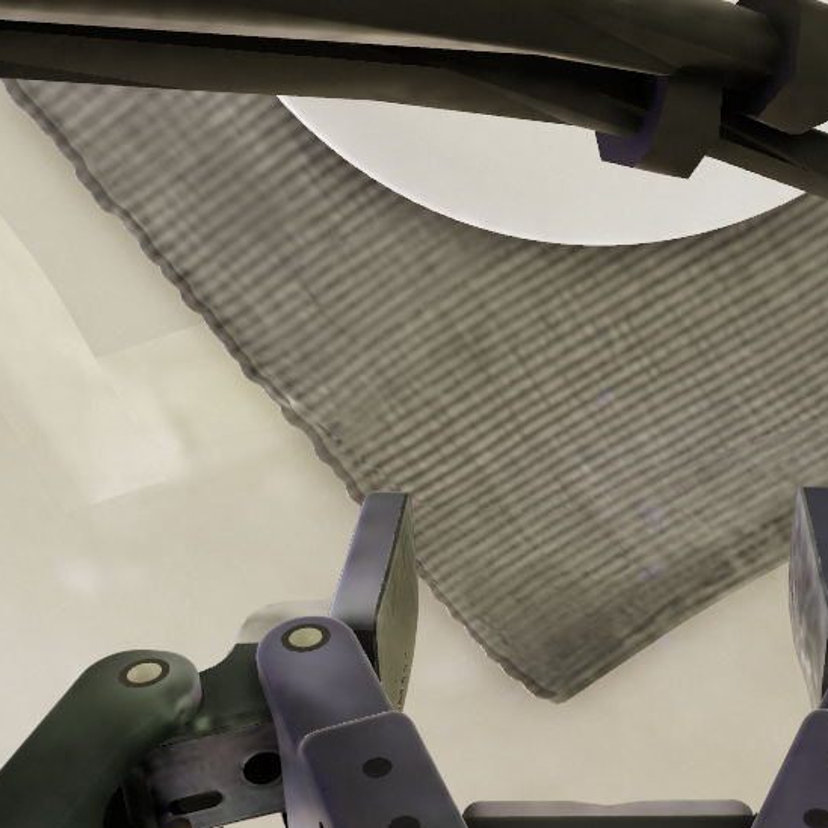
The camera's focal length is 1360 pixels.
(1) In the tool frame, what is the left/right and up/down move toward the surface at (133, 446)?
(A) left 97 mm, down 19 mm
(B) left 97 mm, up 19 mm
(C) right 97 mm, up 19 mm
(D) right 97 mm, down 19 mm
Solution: (A)
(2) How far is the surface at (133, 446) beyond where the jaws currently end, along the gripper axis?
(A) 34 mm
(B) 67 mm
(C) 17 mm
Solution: (B)
